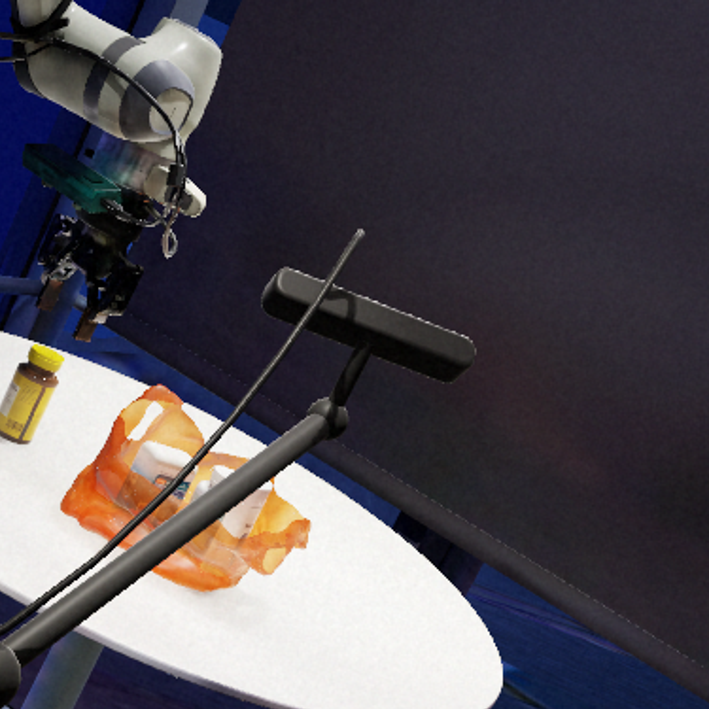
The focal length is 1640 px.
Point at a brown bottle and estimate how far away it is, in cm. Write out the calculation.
Pixel: (10, 415)
Edges: (7, 440), (41, 367)
Span in the image = sqrt((41 - 7)^2 + (440 - 367)^2) = 81 px
Real span: about 9.1 cm
Distance from the camera = focal length * real span / span in the image = 1640 * 9.1 / 81 = 184.2 cm
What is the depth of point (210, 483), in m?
1.746
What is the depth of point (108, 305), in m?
1.750
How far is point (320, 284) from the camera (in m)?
1.272
